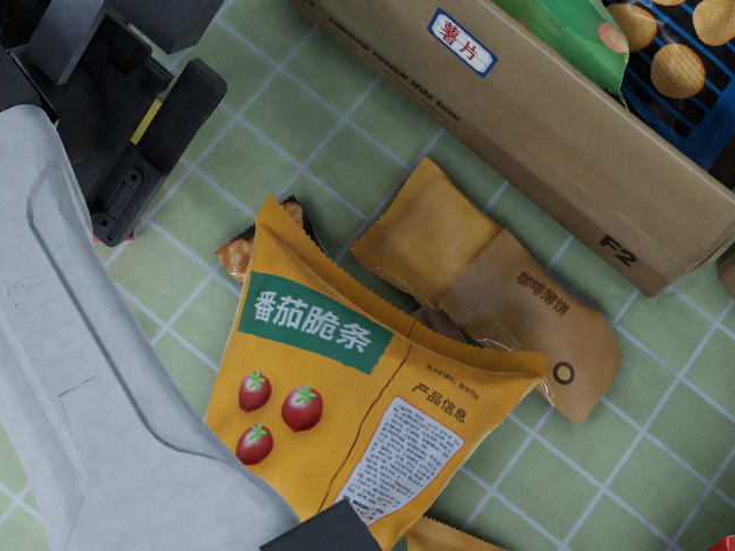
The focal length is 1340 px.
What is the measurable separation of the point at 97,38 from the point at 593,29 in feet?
0.81

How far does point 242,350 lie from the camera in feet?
2.14

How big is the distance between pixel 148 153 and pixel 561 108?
20.0 centimetres

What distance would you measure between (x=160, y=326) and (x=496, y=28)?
240 mm

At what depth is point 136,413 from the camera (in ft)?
1.19

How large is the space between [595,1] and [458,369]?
0.670 feet

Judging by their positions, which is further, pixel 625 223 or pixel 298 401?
pixel 625 223

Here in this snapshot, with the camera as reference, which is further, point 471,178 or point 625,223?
point 471,178

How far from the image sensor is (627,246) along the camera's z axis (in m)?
0.72

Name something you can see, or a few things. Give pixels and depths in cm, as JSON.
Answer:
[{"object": "small snack bag", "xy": [414, 238], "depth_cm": 74.2}, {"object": "brown packet", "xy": [503, 315], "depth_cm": 73.1}]

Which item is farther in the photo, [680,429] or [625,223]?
[680,429]

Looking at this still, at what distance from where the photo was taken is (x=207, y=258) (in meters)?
0.73

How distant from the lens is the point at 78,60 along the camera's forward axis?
1.871 ft

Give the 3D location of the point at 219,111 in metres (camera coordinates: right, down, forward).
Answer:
(-0.083, -0.093, 0.759)

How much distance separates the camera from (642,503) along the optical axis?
0.73 m

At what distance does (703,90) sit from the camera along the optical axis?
0.74 metres

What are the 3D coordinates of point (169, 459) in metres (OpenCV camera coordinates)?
(-0.052, 0.049, 0.354)

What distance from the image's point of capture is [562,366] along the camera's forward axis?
72.4 centimetres
